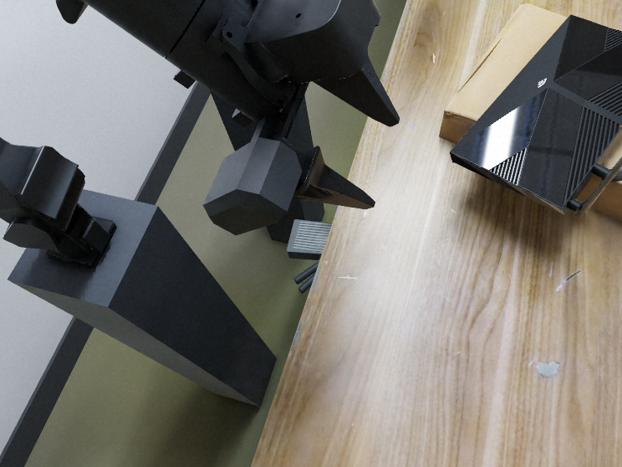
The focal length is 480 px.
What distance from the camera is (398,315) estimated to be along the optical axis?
1.713 feet

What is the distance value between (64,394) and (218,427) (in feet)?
1.551

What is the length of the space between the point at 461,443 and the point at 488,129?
32.6 cm

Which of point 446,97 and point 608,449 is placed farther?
point 446,97

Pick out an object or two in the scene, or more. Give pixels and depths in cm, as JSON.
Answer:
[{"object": "black router", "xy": [594, 98], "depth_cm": 51.1}]

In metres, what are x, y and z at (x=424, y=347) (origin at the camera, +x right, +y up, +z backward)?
(0.121, -0.122, -0.502)

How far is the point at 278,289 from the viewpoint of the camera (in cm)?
149.0

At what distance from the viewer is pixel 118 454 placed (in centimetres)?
132.1

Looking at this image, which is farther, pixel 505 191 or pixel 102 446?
pixel 102 446

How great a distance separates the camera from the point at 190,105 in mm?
1772

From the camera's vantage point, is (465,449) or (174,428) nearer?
(465,449)

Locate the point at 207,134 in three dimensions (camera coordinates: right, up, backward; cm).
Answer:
(-37.9, 36.4, -180.6)

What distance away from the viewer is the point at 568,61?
0.540m

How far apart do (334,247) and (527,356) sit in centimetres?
24.1

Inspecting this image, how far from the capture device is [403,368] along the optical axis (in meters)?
0.495

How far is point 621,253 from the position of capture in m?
0.525

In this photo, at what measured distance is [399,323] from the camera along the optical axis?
51.8 centimetres

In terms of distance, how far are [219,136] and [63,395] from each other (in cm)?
98.3
